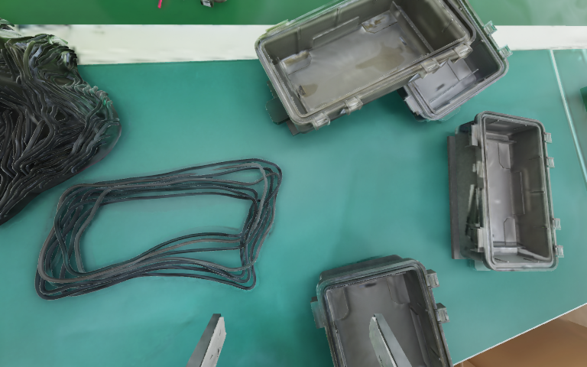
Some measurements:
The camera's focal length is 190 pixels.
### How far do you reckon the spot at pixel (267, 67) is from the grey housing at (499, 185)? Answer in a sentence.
It's about 322 millimeters.

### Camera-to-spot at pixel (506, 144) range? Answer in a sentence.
It's roughly 258 millimeters from the lens.

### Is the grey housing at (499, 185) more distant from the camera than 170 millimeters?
Yes.

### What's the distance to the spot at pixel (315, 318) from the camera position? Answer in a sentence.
That's 174 millimeters.

